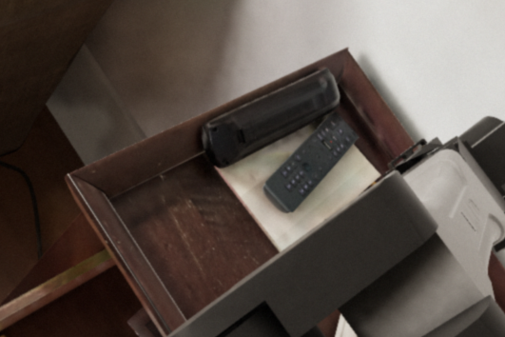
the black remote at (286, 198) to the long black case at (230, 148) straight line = 7.7 cm
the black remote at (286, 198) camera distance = 80.0 cm
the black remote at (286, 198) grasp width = 4.3 cm
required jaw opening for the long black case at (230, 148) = 5.1 cm
